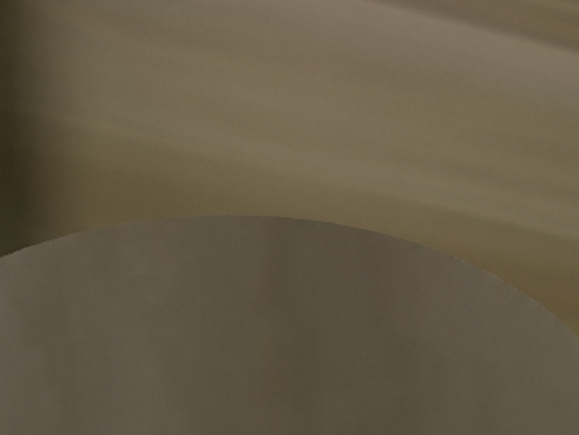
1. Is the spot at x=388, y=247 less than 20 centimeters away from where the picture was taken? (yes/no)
Yes.
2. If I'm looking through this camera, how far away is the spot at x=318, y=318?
8.5 centimeters.
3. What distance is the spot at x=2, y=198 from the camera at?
35.7 centimeters.
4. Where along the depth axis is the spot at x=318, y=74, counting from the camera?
31.7 centimeters.
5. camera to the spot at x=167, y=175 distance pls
34.7 centimeters.
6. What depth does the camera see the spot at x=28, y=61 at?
31.7 centimeters.
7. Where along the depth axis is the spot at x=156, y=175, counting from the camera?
34.7 centimeters.
